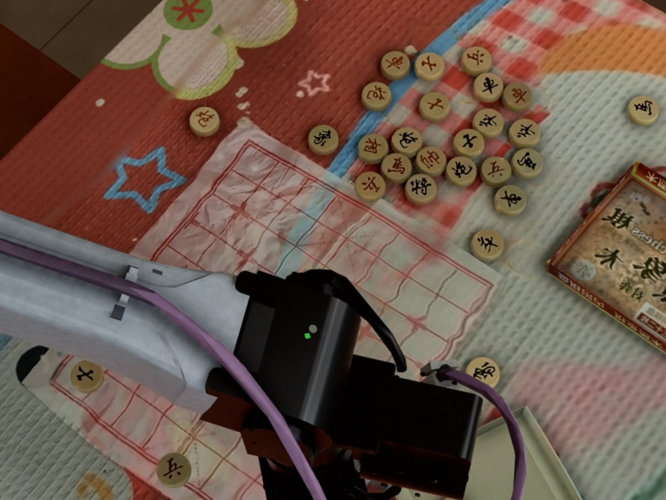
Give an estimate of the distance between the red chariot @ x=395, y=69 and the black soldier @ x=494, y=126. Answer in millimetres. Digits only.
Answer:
103
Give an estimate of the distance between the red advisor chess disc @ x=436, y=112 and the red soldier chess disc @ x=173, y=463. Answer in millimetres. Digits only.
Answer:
375
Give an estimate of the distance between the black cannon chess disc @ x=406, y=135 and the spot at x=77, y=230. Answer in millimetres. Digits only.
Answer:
291
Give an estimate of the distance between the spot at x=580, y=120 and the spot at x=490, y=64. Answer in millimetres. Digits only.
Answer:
93
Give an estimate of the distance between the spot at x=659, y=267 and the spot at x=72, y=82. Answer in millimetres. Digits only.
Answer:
799
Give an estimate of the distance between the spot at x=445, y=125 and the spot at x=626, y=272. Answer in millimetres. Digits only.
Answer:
200
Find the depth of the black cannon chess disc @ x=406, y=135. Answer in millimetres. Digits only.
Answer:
1039
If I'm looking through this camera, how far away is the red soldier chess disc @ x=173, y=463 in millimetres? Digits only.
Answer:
919
